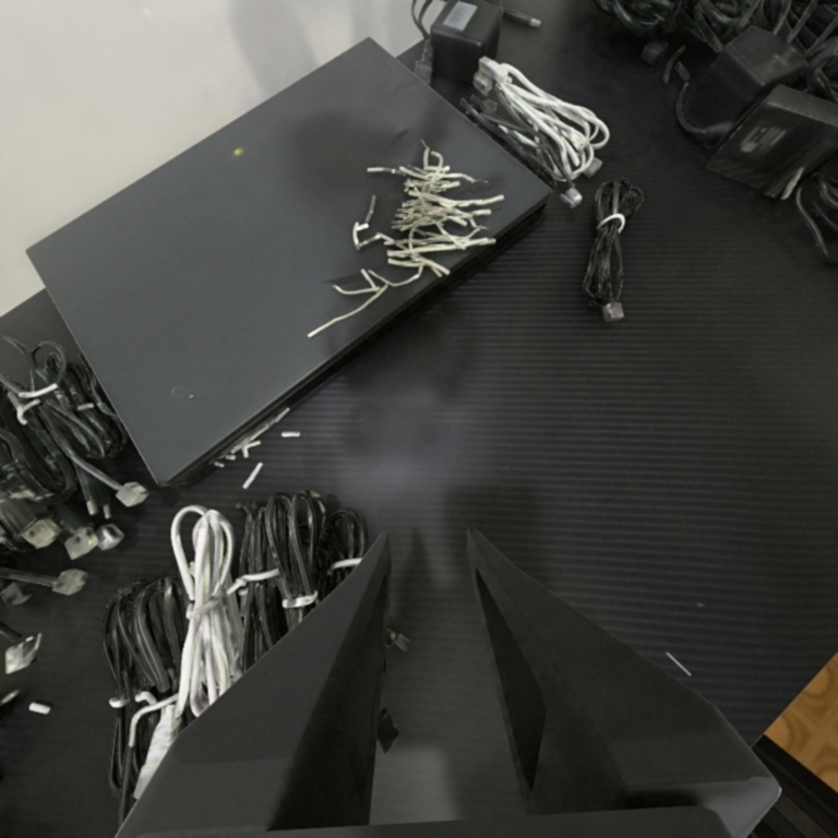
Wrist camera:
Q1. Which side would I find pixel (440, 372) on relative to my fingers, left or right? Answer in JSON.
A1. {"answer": "right"}

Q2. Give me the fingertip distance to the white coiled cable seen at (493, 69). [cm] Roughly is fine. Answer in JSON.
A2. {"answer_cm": 36}

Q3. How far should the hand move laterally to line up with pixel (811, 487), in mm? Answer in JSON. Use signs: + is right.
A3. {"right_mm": 265}

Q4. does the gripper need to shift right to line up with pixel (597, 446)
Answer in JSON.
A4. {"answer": true}

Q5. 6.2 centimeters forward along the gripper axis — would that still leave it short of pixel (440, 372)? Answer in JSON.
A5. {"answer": true}

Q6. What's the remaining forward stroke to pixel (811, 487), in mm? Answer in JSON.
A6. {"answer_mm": 54}

